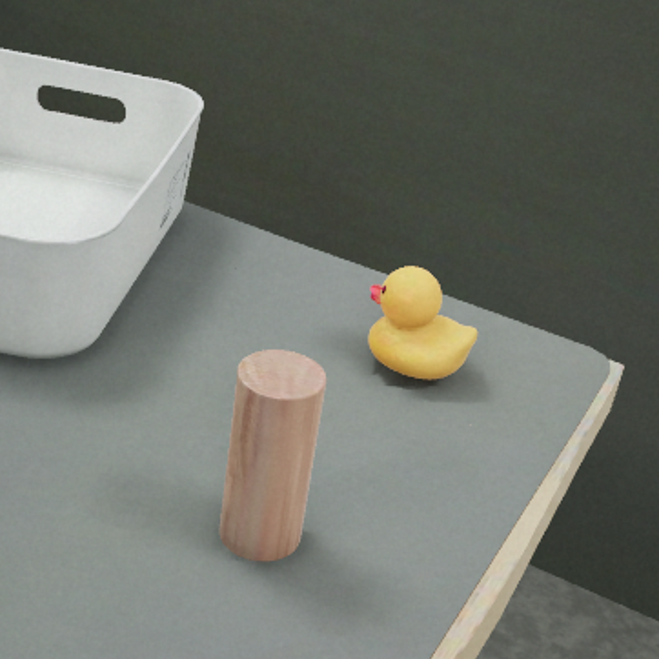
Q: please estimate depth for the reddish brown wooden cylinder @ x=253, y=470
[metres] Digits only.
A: 0.58
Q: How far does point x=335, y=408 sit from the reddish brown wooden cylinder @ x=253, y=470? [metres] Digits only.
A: 0.17
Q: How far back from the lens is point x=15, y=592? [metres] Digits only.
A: 0.57
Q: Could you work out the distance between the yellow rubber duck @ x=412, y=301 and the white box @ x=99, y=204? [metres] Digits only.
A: 0.30
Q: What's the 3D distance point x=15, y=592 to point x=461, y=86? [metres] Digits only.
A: 1.11
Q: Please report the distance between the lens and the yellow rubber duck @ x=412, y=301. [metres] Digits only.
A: 0.75
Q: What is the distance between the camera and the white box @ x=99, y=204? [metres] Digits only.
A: 0.93
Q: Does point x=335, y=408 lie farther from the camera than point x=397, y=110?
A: no
